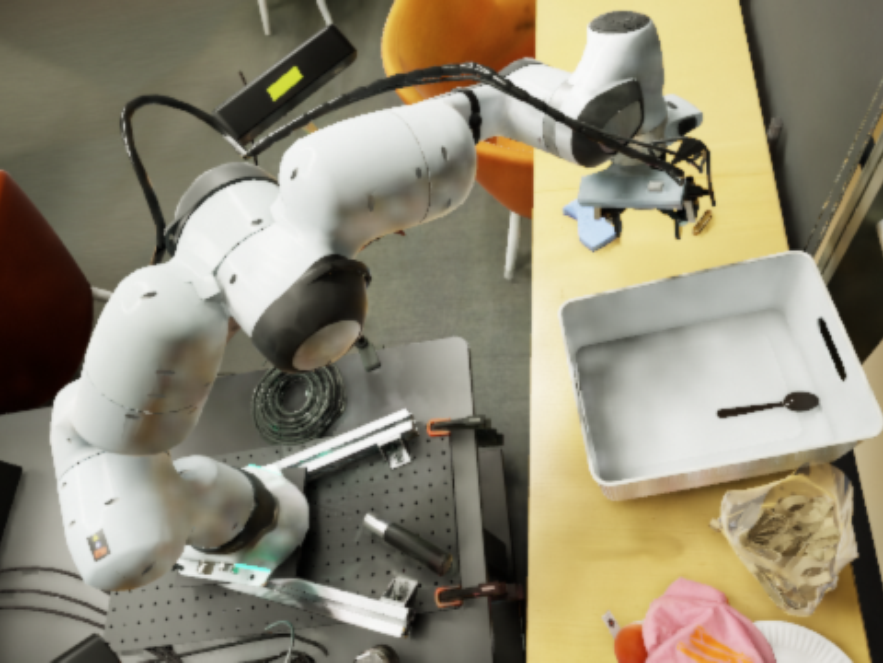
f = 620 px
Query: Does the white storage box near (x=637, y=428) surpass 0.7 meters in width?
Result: No.
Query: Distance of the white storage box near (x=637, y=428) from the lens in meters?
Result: 0.998 meters.
